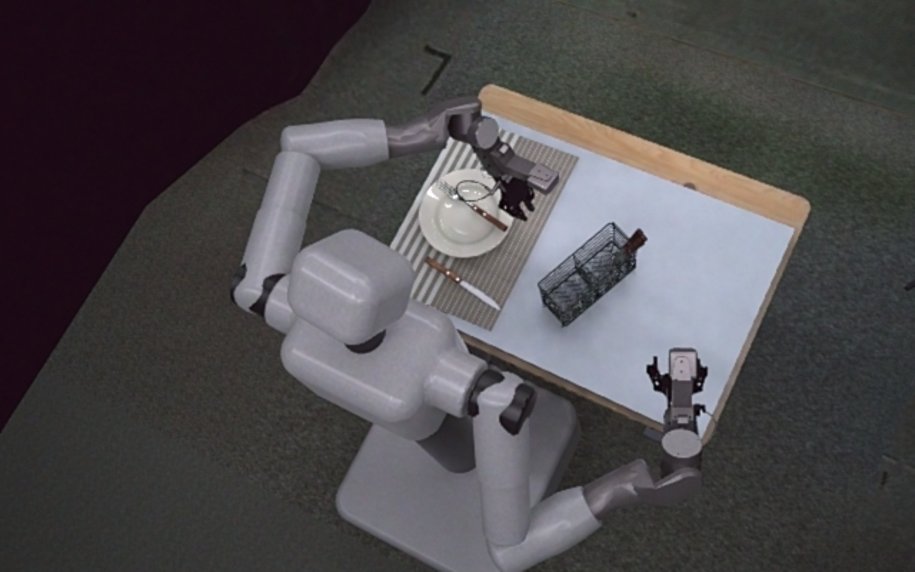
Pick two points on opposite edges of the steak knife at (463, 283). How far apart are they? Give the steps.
Actual span ≈ 20.1 cm
Edges: (425, 258), (498, 306)
Apparent span = √((498 − 425)² + (306 − 258)²) = 87 px
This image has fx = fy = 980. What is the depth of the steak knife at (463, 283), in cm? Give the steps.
Depth = focal length × actual span / apparent span = 980 × 20.1 / 87 = 226.4 cm
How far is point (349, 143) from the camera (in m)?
1.793
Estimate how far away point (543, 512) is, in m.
1.651
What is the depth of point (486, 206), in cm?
222.0
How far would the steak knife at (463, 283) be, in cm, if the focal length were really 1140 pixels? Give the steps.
Depth = focal length × actual span / apparent span = 1140 × 20.1 / 87 = 263.4 cm
